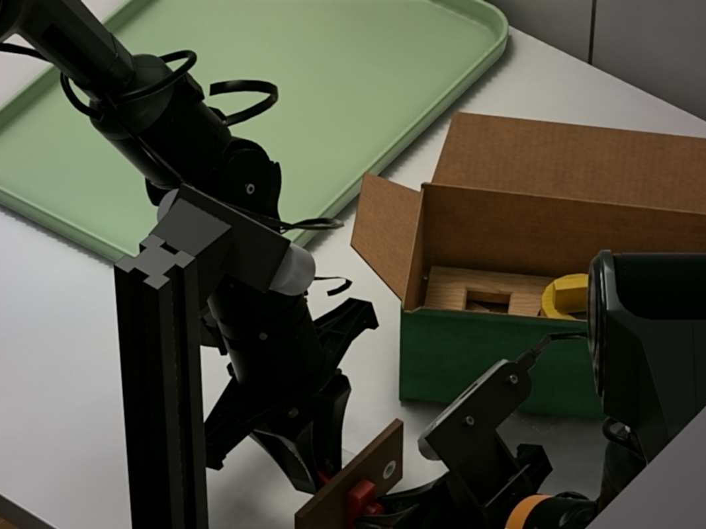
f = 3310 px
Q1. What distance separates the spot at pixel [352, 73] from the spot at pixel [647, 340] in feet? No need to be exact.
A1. 3

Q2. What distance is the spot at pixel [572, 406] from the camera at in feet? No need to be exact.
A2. 7

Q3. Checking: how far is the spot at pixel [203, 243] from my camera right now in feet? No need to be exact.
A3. 5

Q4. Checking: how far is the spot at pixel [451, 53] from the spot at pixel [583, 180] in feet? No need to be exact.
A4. 1

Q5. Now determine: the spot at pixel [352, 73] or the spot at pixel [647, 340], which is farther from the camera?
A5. spot at pixel [352, 73]

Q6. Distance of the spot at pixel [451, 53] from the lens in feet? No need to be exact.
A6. 8

